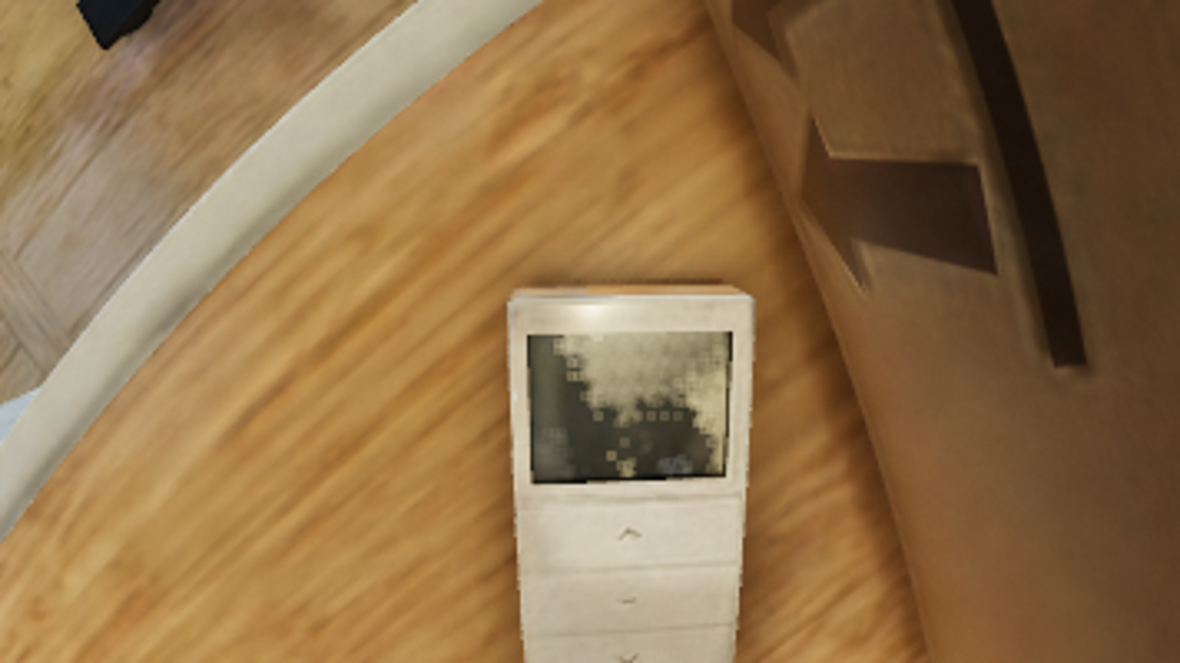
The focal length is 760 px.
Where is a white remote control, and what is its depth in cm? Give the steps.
Position in the image: (611, 409)
Edge pixels: (517, 570), (738, 570)
Apparent size = 738 - 517 = 221 px
Real size: about 4.1 cm
Depth = focal length * real size / apparent size = 760 * 4.1 / 221 = 14.1 cm
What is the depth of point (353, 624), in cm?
14.9
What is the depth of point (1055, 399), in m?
0.07
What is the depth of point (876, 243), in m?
0.10
